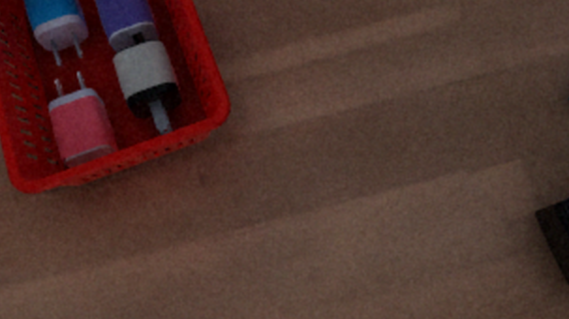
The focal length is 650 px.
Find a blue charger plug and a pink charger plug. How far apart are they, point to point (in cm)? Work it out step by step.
Blue charger plug: pixel (55, 0), depth: about 35.9 cm
Pink charger plug: pixel (83, 111), depth: about 33.7 cm
Offset across the image: about 6.5 cm
Depth offset = 35.9 - 33.7 = 2.2 cm
Distance = sqrt(offset across the image^2 + depth offset^2) = sqrt(6.5^2 + 2.2^2) = 6.9 cm
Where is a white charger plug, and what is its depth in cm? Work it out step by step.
Pixel: (153, 92)
Edges: (125, 97), (176, 80)
Span in pixels = sqrt((176 - 125)^2 + (97 - 80)^2) = 54 px
True span: about 2.8 cm
Distance = focal length * true span / span in pixels = 650 * 2.8 / 54 = 33.7 cm
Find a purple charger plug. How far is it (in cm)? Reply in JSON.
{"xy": [121, 4], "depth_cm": 35.4}
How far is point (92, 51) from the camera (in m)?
0.380
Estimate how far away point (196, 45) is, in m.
0.322
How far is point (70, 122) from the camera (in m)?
0.335
